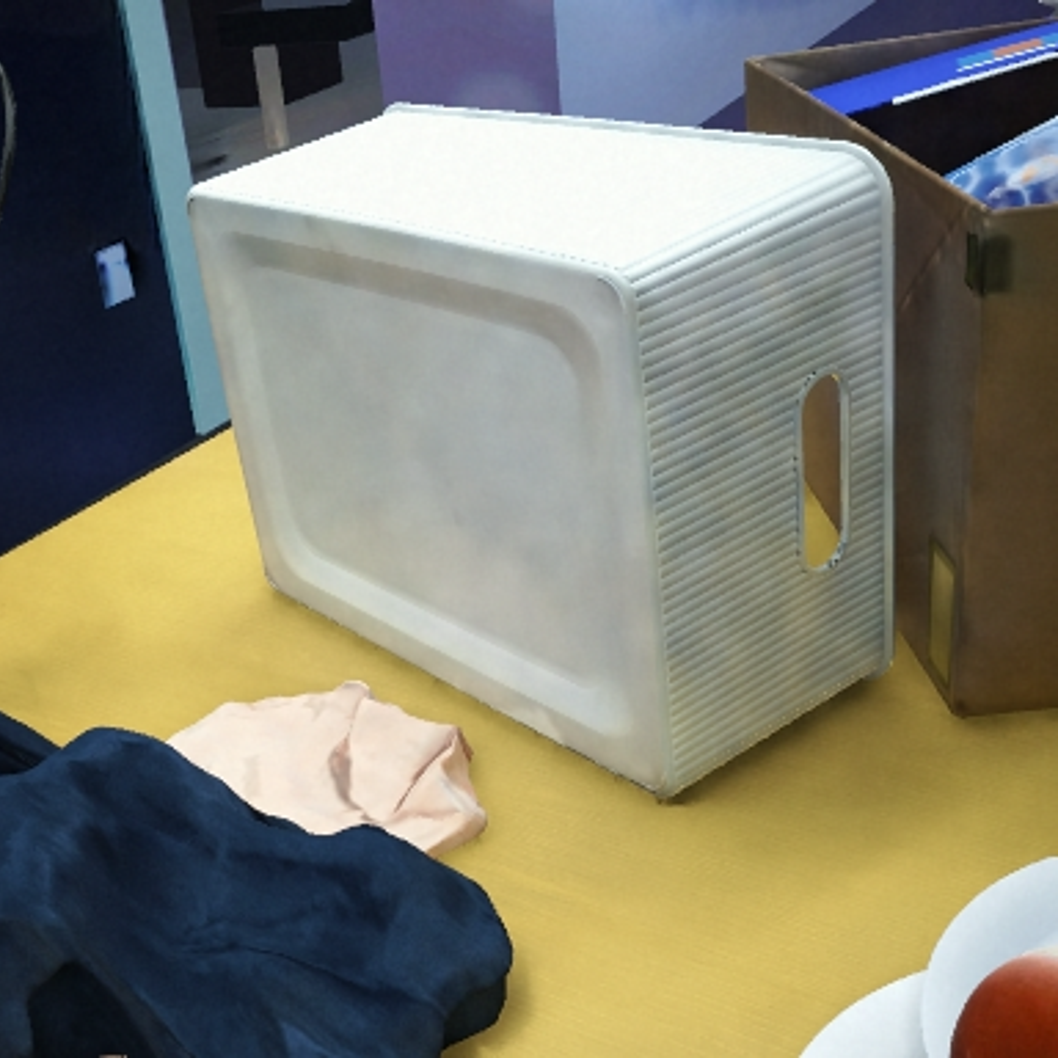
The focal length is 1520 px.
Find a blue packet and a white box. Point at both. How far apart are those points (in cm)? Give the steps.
Blue packet: pixel (990, 56), depth ≈ 103.2 cm
White box: pixel (417, 296), depth ≈ 75.3 cm
Difference across the image ≈ 45.1 cm
Depth difference = 103.2 - 75.3 = 27.9 cm
Total distance = √(difference across the image² + depth difference²) = √(45.1² + 27.9²) = 53.0 cm
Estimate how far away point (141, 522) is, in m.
1.140
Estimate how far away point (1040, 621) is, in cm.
75.0
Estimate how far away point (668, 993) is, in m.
0.627
